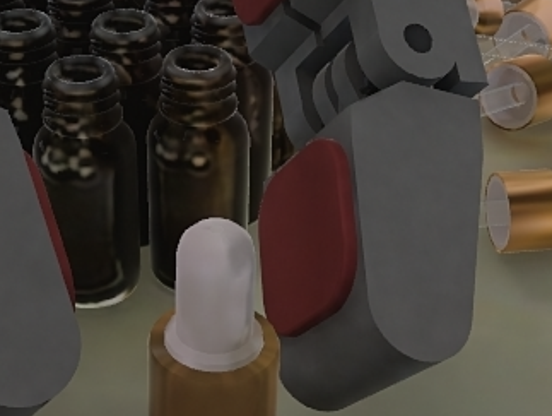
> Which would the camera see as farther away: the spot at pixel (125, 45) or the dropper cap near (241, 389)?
spot at pixel (125, 45)
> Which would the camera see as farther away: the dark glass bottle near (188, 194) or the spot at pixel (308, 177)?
dark glass bottle near (188, 194)
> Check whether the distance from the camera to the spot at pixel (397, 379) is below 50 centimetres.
yes
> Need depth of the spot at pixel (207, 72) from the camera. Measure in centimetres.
26.8
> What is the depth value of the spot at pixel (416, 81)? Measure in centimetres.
22.0
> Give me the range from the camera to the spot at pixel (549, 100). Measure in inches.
14.0
